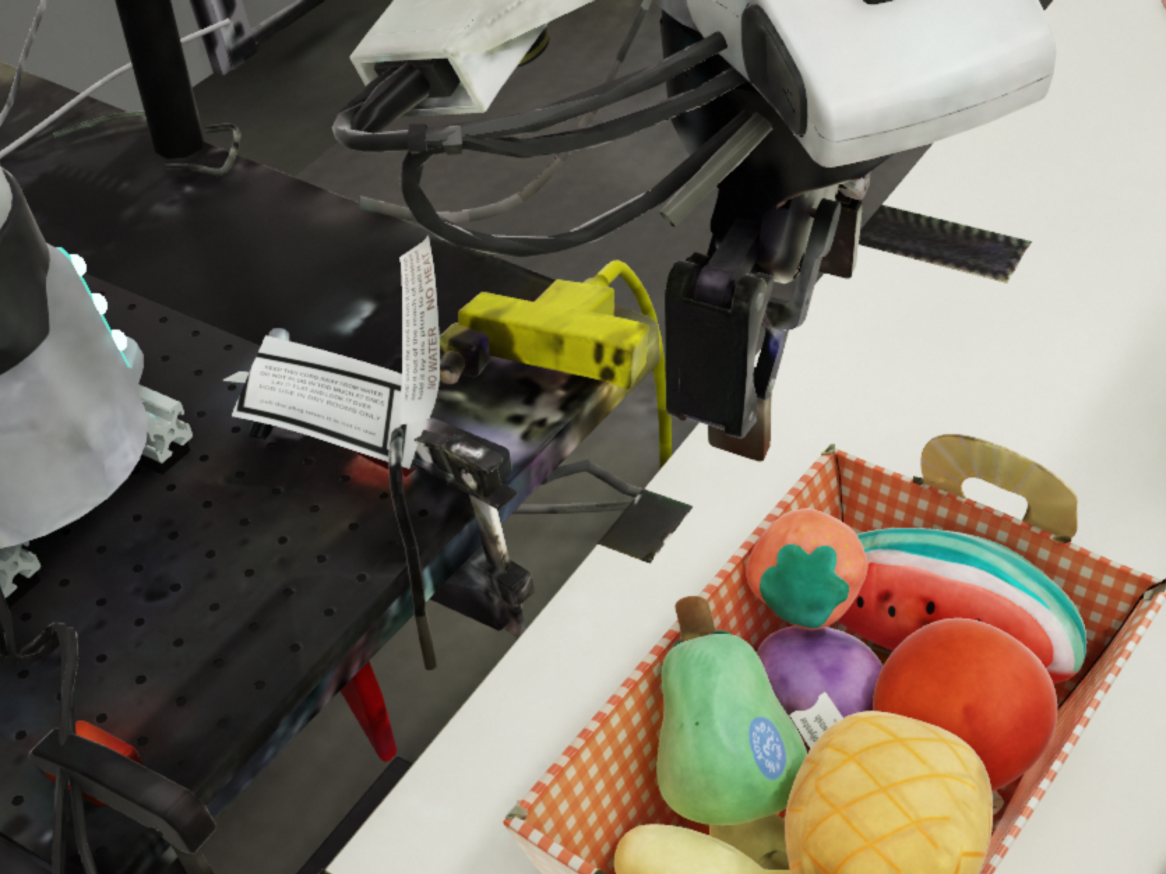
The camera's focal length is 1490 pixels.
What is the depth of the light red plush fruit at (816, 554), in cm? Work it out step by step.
Actual size ≈ 5.2 cm
Edge pixels: (776, 614), (839, 520)
Size in the image = sqrt((839 - 776)^2 + (614 - 520)^2) = 113 px
Distance from the camera = focal length * actual size / size in the image = 1490 * 5.2 / 113 = 68.6 cm
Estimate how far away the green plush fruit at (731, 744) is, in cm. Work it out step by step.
Actual size ≈ 7.9 cm
Edge pixels: (727, 825), (738, 638)
Size in the image = sqrt((738 - 727)^2 + (825 - 638)^2) = 187 px
Distance from the camera = focal length * actual size / size in the image = 1490 * 7.9 / 187 = 62.9 cm
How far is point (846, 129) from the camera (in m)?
0.348
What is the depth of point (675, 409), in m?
0.473
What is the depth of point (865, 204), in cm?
237.6
